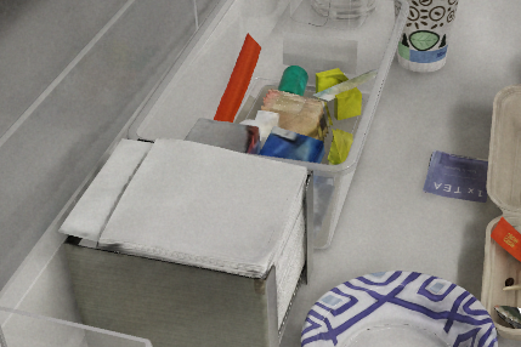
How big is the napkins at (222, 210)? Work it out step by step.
Actual size ≈ 12.5 cm
Edge pixels: (125, 191), (286, 223)
Apparent size = √((286 - 125)² + (223 - 191)²) = 164 px
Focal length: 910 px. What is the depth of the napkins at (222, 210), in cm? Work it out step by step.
Distance = focal length · actual size / apparent size = 910 · 12.5 / 164 = 69.4 cm
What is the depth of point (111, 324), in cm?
71.0
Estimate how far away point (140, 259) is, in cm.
65.7
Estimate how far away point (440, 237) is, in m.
0.857
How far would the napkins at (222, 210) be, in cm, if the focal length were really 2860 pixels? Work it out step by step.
Distance = focal length · actual size / apparent size = 2860 · 12.5 / 164 = 218.0 cm
